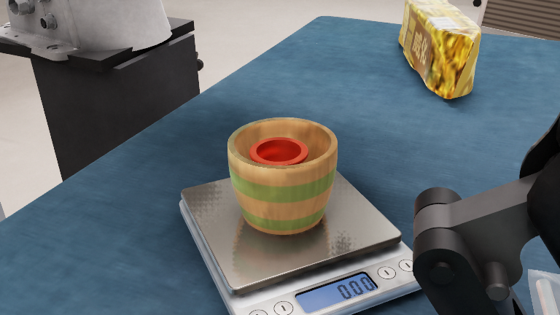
Q: Depth comparison between the small cup @ (289, 200) and the golden snack package @ (435, 34): which is farther?
A: The golden snack package
Q: So is the spot at pixel (88, 260) further from the camera than 6 inches, would you say?
A: Yes
Q: Depth estimate for the spot at pixel (88, 309), please. Use inches. Round it.
A: 10 inches
Q: Depth-wise, how much farther is the spot at pixel (24, 25) than the spot at pixel (284, 264), in inches? Round it.
A: 14 inches
Q: Depth to the spot at pixel (370, 52), please. Use inches. Round it.
A: 24 inches
Q: What is the depth value of the spot at pixel (212, 304), in inches? Round it.
A: 10 inches
Q: Length of the straight line joining the golden snack package @ (435, 34) and the small cup @ (289, 200), in inches? Round it.
A: 11 inches
Q: how far the spot at pixel (212, 304) from the spot at pixel (88, 260)
Use inches. Round it.
A: 3 inches
